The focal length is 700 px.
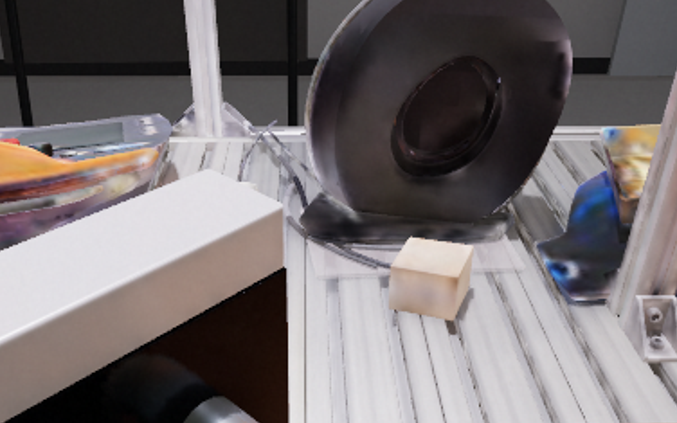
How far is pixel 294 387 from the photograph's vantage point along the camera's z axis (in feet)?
1.521

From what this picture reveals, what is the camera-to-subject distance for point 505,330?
0.525 metres

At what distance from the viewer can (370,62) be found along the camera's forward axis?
1.902 ft

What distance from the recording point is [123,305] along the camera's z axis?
0.343ft

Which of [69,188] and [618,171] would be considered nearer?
[69,188]

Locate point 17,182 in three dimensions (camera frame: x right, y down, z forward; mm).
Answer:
(-234, -21, 497)

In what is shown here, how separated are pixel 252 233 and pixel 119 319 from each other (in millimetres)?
28

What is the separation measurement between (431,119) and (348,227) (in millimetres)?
132

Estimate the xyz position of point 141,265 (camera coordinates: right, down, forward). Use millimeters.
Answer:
(-31, 9, 107)

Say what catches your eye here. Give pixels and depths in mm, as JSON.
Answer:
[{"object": "wooden cube", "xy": [443, 278], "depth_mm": 517}]

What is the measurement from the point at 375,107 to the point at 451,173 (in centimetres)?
9.0

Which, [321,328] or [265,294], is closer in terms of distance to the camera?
[265,294]

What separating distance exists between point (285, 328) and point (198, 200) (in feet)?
0.103

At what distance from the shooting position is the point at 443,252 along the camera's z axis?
0.542m

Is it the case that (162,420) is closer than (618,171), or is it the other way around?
(162,420)

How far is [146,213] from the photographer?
122 millimetres

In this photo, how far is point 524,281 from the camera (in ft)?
1.911

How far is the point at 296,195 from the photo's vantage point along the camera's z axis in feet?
2.324
